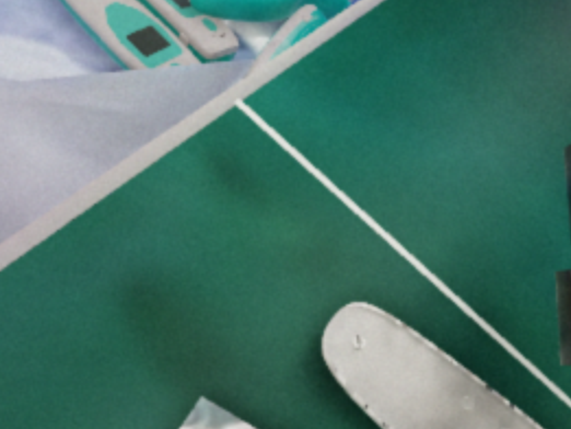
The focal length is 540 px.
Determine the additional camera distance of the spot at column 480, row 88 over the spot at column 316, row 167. 42 millimetres
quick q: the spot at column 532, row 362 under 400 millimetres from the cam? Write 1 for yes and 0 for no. 1
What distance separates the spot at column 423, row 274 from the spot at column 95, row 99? 258 millimetres
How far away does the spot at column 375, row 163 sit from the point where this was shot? 223 millimetres
